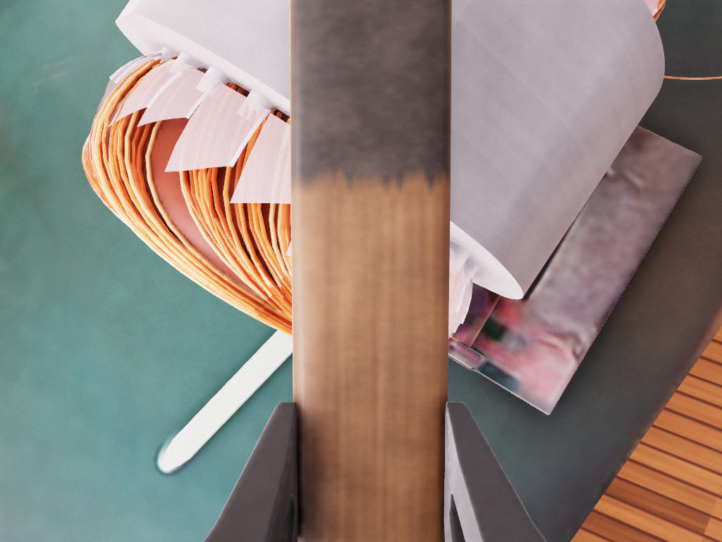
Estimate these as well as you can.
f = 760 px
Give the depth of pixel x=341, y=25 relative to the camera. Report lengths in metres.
0.120 m
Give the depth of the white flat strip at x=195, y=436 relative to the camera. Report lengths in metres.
0.366 m
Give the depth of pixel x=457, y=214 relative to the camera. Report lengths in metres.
0.180 m
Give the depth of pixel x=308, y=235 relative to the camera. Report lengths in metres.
0.125 m
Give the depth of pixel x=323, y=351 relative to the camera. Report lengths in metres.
0.126 m
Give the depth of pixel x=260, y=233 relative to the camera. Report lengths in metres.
0.176 m
